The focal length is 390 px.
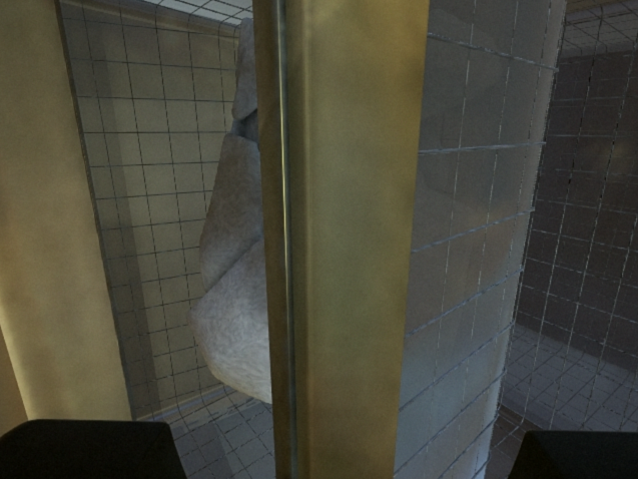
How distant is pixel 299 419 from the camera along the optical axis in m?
0.102

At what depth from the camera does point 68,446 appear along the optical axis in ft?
0.144

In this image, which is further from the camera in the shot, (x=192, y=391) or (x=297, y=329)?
(x=192, y=391)

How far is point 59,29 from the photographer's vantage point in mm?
387

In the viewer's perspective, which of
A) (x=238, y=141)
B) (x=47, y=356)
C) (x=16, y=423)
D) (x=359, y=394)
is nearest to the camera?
(x=359, y=394)

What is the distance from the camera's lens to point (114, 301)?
0.466 meters

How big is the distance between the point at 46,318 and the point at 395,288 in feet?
1.706

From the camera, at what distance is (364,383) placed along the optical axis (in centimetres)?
10.7

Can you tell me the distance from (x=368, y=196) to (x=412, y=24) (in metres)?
0.039

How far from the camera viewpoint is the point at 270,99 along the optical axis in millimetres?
81

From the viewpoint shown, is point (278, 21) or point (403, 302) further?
point (403, 302)

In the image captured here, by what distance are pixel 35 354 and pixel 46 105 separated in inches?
11.57

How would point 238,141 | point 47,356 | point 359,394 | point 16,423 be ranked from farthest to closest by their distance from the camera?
point 47,356 → point 16,423 → point 238,141 → point 359,394

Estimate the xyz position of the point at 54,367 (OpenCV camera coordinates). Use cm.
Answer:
(-33.6, 16.3, 49.5)

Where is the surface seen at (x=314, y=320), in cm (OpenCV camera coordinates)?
(-0.1, 1.9, 9.1)

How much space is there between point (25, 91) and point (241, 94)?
30.5cm

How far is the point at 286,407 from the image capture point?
100 millimetres

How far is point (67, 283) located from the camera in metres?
0.482

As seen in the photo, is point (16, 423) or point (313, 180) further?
point (16, 423)

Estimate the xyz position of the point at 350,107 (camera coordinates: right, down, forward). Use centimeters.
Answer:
(0.7, -2.8, 8.3)

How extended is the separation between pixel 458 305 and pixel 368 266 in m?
0.096

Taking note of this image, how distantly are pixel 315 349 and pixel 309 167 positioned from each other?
4.3cm

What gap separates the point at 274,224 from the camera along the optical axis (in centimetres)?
8.9
